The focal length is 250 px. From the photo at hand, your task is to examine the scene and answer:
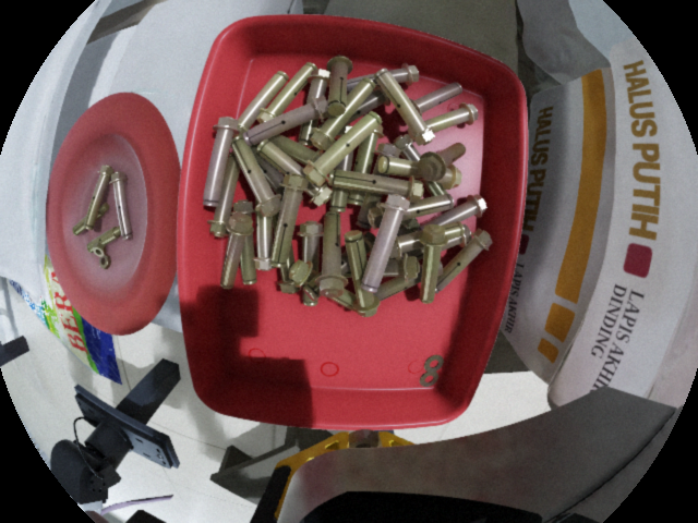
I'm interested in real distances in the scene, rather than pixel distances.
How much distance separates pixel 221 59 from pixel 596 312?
32.7 cm

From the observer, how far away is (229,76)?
0.436ft

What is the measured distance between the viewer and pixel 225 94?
13.6 cm

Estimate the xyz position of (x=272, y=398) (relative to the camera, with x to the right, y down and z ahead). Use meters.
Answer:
(-0.065, 0.117, 0.186)

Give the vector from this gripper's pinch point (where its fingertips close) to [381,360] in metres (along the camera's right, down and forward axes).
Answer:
(0.021, 0.003, 0.106)

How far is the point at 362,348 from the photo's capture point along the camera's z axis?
7.80 inches

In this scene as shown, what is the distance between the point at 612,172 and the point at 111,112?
0.435 meters

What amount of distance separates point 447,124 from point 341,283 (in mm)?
137

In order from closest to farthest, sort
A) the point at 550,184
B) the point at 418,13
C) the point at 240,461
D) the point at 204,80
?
the point at 204,80 < the point at 418,13 < the point at 550,184 < the point at 240,461

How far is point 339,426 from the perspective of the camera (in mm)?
174

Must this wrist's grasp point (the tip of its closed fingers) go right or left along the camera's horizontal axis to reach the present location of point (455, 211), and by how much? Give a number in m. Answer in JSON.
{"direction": "right", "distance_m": 0.071}

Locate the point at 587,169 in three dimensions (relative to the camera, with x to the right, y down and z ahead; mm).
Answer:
(235, -91, 156)

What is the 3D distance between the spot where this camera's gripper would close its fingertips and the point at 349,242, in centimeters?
10.5

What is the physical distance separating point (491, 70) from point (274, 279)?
0.237 meters

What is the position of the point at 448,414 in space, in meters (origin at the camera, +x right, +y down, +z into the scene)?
(0.090, 0.138, 0.185)

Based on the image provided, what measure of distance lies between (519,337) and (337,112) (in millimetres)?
277

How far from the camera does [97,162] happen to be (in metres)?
0.142

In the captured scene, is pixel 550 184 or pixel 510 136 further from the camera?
pixel 550 184

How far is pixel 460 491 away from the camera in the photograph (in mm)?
10

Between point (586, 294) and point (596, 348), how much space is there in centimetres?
5.0

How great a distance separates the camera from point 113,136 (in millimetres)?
129

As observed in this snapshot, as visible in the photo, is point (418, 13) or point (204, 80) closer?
point (204, 80)

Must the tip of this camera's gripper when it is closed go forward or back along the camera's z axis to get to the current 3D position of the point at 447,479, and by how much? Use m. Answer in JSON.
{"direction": "back", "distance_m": 0.085}

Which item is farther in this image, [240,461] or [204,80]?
[240,461]

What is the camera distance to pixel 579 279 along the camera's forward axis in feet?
0.507

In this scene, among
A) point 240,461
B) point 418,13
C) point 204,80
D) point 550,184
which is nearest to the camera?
point 204,80

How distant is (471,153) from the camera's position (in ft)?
0.566
